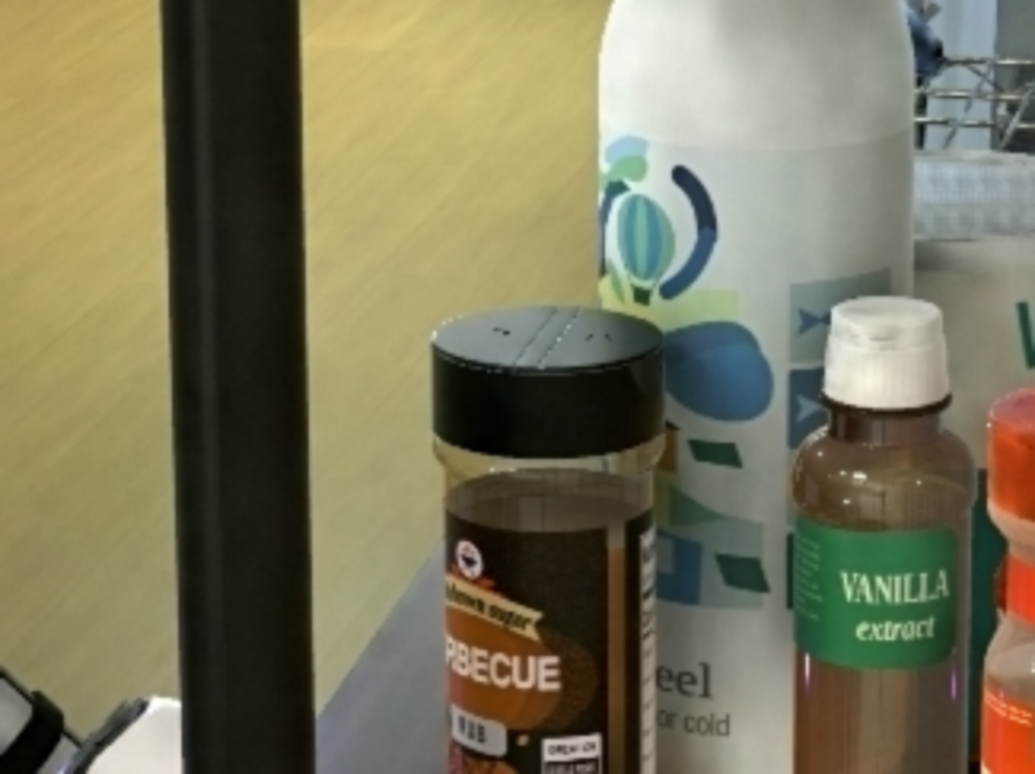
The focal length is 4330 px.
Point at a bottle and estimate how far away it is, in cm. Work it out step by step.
Position in the image: (867, 581)
Opposite edges: (793, 581), (971, 581)
Apparent span = 971 - 793 = 178 px
Real span ~ 4.2 cm
Distance = focal length * real span / apparent span = 4330 * 4.2 / 178 = 102.2 cm
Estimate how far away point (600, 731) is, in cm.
101.5
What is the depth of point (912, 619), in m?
1.012
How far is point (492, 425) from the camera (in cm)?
99.2
